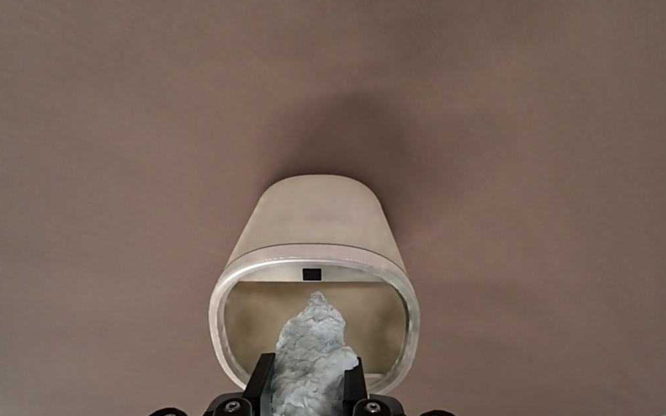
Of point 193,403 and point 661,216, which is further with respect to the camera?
point 193,403

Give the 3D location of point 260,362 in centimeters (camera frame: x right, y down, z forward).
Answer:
(-3.2, 6.5, 13.9)

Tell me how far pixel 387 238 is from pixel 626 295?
32.4 cm

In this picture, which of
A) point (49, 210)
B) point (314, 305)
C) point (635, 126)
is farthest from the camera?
point (49, 210)

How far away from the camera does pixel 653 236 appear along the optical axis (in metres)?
0.331

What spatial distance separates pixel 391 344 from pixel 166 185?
24.3 centimetres

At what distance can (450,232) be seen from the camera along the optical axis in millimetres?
325

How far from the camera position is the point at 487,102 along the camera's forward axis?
0.264 m

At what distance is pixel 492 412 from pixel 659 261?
0.278m

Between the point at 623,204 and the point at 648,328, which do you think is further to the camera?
the point at 648,328

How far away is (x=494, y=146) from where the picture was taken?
0.282 m

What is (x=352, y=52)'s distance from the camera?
24.2 cm

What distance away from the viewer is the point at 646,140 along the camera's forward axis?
0.283 meters

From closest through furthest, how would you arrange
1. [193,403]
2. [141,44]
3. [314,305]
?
[314,305] → [141,44] → [193,403]

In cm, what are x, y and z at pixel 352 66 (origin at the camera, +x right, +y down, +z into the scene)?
(1.4, -11.4, 24.7)

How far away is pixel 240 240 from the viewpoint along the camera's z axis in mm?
216

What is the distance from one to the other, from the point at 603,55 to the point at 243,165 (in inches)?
11.96

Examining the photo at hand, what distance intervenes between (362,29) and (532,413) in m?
0.536

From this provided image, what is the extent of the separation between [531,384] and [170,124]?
0.524 meters

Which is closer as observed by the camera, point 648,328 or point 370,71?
point 370,71

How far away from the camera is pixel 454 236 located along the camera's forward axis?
1.074ft

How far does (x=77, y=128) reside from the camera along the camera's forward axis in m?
0.265

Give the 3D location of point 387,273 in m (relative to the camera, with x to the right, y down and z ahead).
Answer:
(0.029, 0.035, 0.179)
